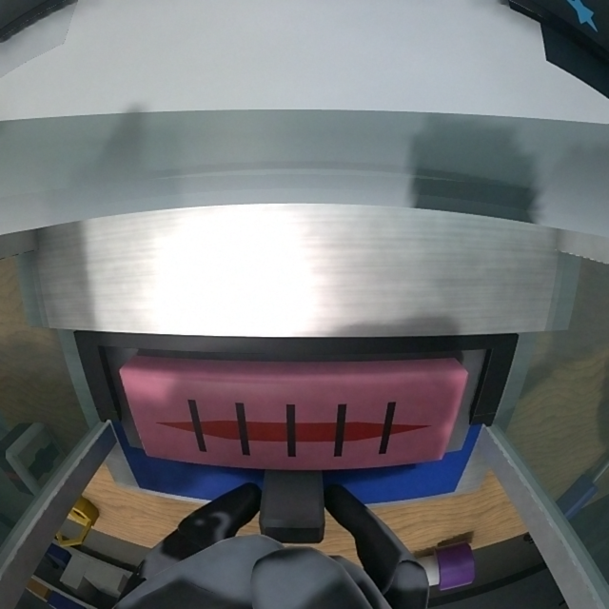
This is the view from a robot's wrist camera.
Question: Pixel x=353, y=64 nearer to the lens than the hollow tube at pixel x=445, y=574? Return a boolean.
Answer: true

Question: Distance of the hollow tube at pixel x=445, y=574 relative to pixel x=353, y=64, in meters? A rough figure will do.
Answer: ~0.29 m

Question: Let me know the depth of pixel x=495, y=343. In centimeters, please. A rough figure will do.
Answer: The camera is 9 cm from pixel x=495, y=343.

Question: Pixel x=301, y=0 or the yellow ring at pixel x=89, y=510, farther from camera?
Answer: That's the yellow ring at pixel x=89, y=510.

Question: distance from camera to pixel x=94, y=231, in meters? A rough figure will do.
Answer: Looks like 0.07 m.

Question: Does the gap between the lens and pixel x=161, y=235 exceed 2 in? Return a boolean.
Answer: true

